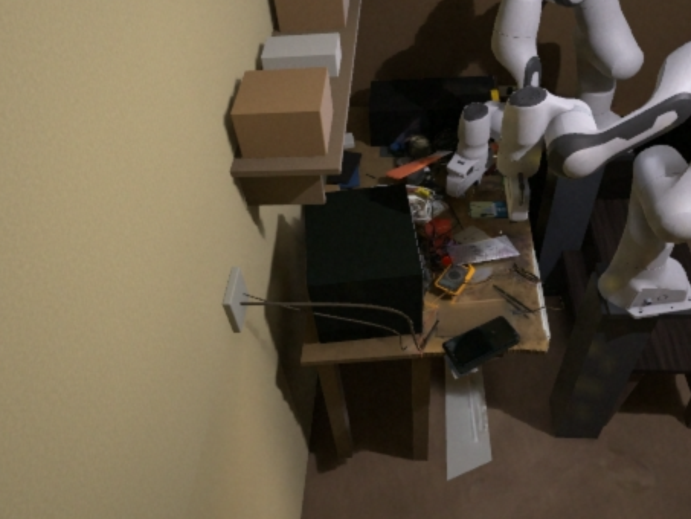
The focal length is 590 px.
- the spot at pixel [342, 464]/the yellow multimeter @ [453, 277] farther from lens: The spot at pixel [342, 464].
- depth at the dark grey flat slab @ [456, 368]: 1.45 m.
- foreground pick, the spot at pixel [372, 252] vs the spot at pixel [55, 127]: The spot at pixel [55, 127].
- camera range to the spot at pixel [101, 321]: 0.72 m.
